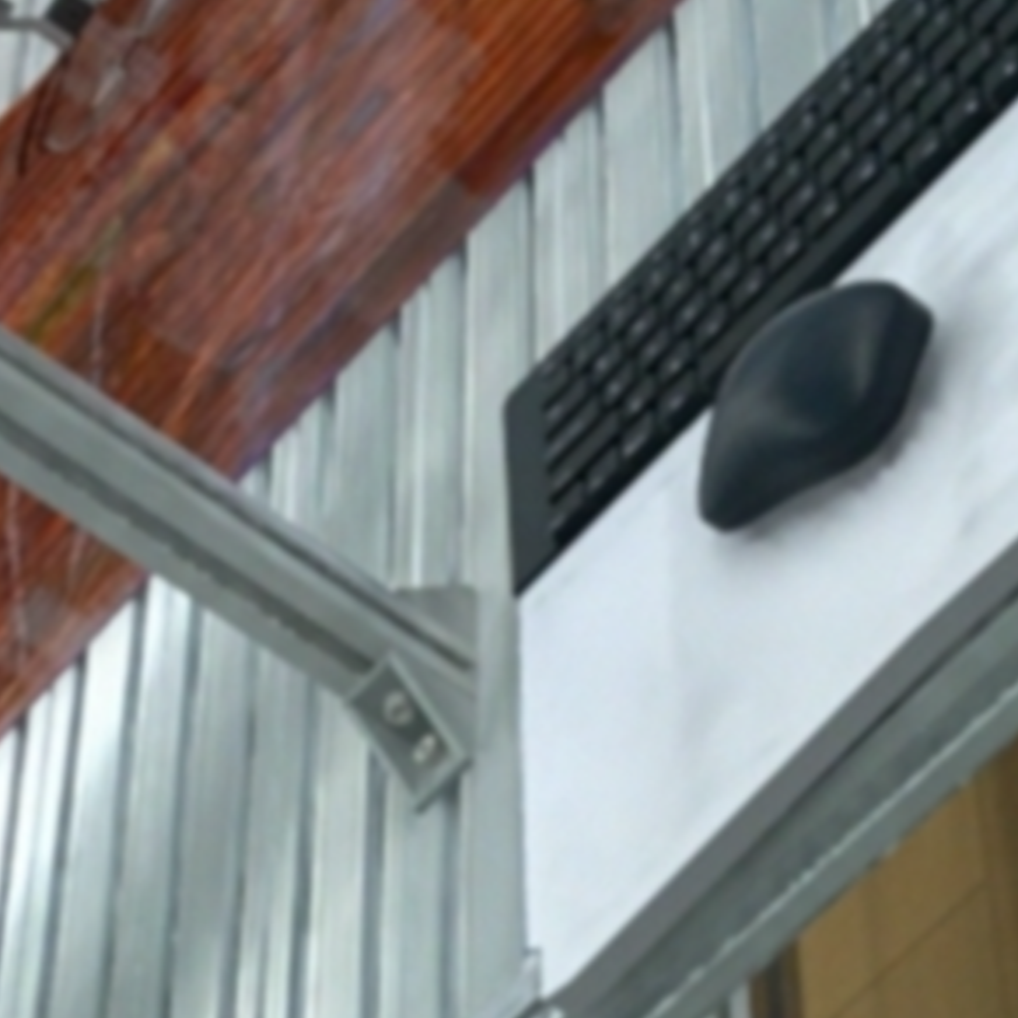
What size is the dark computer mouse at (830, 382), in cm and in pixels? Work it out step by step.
True size ≈ 8.1 cm
Edge pixels: (703, 451), (933, 328)
Apparent size = √((933 - 703)² + (451 - 328)²) = 261 px
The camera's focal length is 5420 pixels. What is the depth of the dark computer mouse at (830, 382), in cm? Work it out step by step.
Distance = focal length × true size / apparent size = 5420 × 8.1 / 261 = 168.2 cm
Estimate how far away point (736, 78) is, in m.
1.903
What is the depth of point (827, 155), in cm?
174.0
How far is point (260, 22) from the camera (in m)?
2.418
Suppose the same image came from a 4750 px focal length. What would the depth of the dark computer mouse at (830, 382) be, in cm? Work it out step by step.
Distance = focal length × true size / apparent size = 4750 × 8.1 / 261 = 147.4 cm
